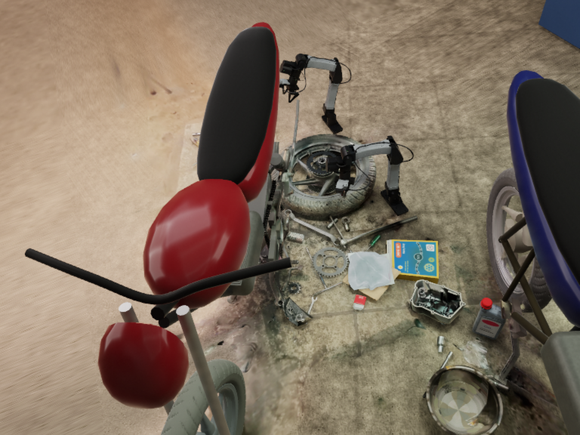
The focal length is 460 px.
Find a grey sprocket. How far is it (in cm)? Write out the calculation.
Pixel: (342, 254)
Edges: (313, 266), (345, 257)
Size in pixels = sqrt((345 - 313)**2 + (266 - 257)**2) = 33 px
Real size ~ 18.0 cm
Depth = focal length * real size / size in pixels = 460 * 18.0 / 33 = 250.9 cm
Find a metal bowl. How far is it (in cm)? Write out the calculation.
Pixel: (476, 397)
Edges: (425, 399), (501, 399)
Size in pixels = 501 - 425 = 76 px
Real size ~ 28.7 cm
Depth = focal length * real size / size in pixels = 460 * 28.7 / 76 = 173.7 cm
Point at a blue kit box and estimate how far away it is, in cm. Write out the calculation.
Pixel: (422, 266)
Edges: (390, 260), (437, 262)
Size in pixels = sqrt((437 - 390)**2 + (262 - 260)**2) = 47 px
Real size ~ 23.2 cm
Depth = focal length * real size / size in pixels = 460 * 23.2 / 47 = 227.1 cm
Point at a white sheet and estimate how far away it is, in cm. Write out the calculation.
Pixel: (377, 268)
Edges: (348, 270), (388, 270)
Size in pixels = 388 - 348 = 40 px
Real size ~ 20.7 cm
Depth = focal length * real size / size in pixels = 460 * 20.7 / 40 = 238.1 cm
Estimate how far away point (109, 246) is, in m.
2.678
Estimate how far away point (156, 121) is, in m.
3.373
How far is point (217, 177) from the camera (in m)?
1.623
